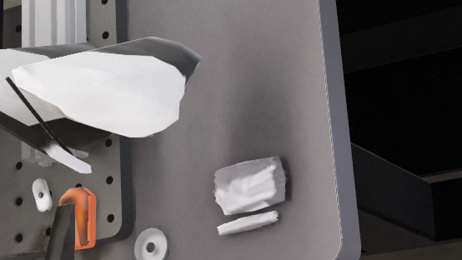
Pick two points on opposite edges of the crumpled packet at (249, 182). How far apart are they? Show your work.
Actual size ≈ 3.1 cm
Edge pixels: (244, 161), (256, 209)
Size in pixels = √((256 - 244)² + (209 - 161)²) = 49 px
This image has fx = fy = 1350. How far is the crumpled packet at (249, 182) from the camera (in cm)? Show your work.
Depth = focal length · actual size / size in pixels = 1350 · 3.1 / 49 = 85.4 cm
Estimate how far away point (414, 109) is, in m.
1.57
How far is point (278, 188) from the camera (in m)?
0.80
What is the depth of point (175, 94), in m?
0.74
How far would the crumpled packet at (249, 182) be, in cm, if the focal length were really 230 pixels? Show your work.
Depth = focal length · actual size / size in pixels = 230 · 3.1 / 49 = 14.6 cm
